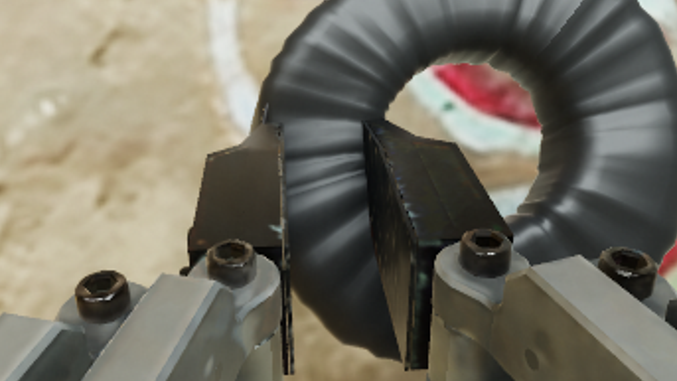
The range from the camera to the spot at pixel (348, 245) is 11.2 centimeters.
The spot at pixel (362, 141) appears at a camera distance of 11.6 centimeters.
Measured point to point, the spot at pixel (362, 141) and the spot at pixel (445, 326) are 5.2 centimeters apart.
